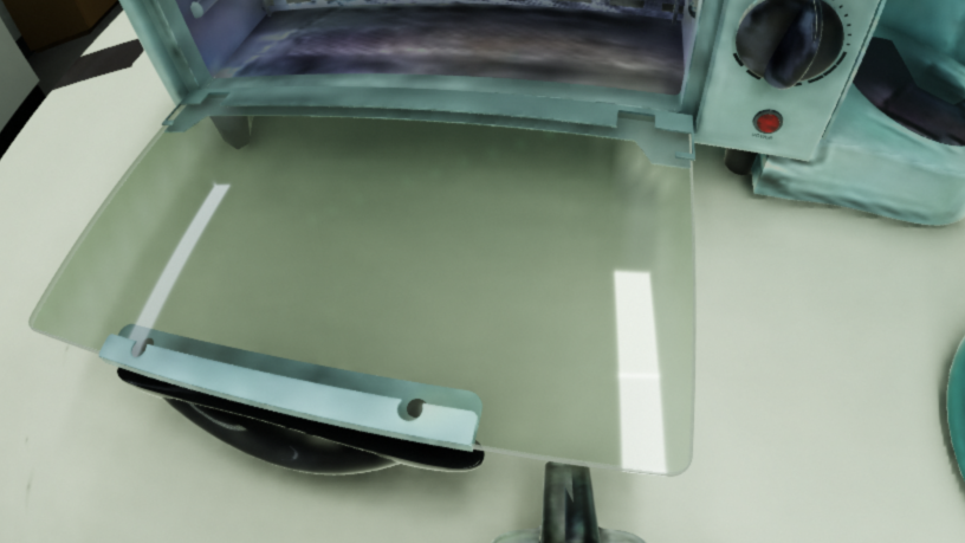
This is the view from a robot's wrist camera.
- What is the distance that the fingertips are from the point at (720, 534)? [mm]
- 64 millimetres.
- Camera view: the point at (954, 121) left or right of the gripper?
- Right.
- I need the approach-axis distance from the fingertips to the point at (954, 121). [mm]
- 110 millimetres.
